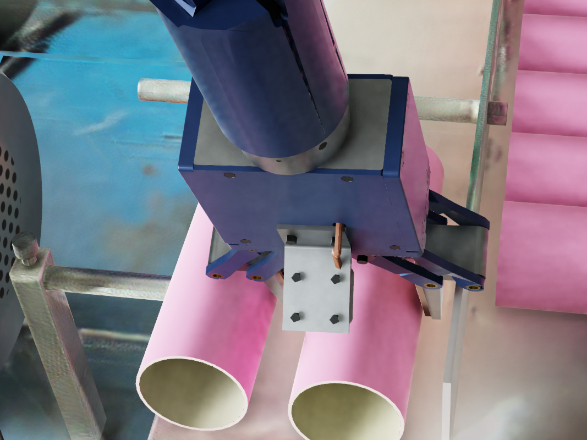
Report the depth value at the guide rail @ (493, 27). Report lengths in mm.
773 mm
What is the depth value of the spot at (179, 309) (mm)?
642 mm
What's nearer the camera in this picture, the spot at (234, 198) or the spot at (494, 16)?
the spot at (234, 198)
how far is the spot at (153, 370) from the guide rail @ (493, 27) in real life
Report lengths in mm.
278 mm
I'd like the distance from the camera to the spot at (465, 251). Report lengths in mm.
596 mm
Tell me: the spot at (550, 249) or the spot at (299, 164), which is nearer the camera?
the spot at (299, 164)
